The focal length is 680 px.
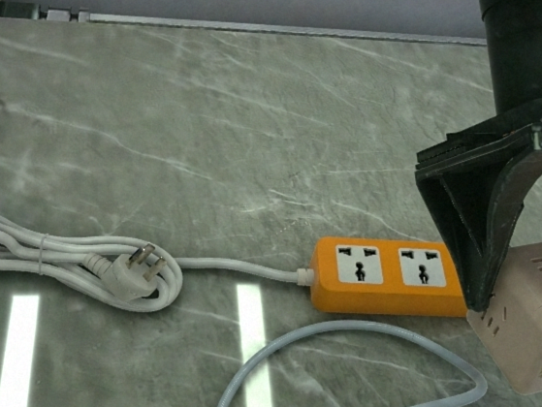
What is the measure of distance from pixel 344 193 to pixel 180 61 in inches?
8.44

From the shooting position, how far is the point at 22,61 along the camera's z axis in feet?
2.111

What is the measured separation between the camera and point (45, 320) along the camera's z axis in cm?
48.4

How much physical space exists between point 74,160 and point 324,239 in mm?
222

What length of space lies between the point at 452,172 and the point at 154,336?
251 millimetres

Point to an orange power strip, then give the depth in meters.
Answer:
(407,275), 0.508 meters

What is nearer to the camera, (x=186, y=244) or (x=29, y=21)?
(x=186, y=244)

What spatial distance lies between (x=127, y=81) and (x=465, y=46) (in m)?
0.370

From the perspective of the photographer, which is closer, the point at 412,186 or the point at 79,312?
the point at 79,312

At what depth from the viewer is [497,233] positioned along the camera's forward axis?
1.070 feet

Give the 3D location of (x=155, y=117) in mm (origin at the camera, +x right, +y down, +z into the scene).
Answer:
(-103, -77, 621)

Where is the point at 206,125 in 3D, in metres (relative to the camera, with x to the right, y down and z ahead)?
(-0.058, -0.071, 0.623)

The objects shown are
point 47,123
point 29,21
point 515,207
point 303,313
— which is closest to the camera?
point 515,207

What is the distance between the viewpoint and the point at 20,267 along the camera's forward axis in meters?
0.490

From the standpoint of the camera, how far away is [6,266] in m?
0.488

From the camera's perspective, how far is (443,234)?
36.7 cm

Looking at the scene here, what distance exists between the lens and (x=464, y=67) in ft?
2.388

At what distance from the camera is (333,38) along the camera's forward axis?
72.8cm
